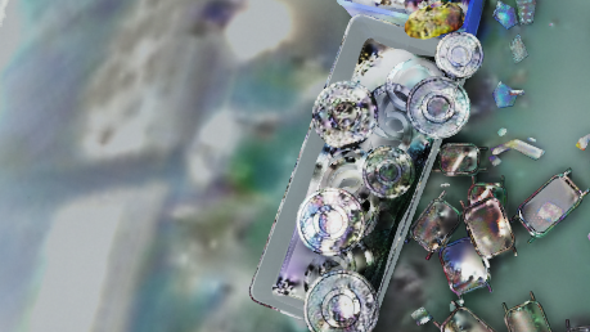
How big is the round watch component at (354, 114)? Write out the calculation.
True size ≈ 5.1 cm
Endpoints: (312, 114), (379, 114)
Size in pixels = 379 − 312 = 67 px
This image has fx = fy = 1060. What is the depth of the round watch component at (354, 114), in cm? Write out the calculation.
Distance = focal length × true size / size in pixels = 1060 × 5.1 / 67 = 80.7 cm
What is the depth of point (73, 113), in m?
0.87
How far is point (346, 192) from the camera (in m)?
0.78
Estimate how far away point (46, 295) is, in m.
0.86
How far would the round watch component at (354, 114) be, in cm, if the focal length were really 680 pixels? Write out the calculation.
Distance = focal length × true size / size in pixels = 680 × 5.1 / 67 = 51.8 cm
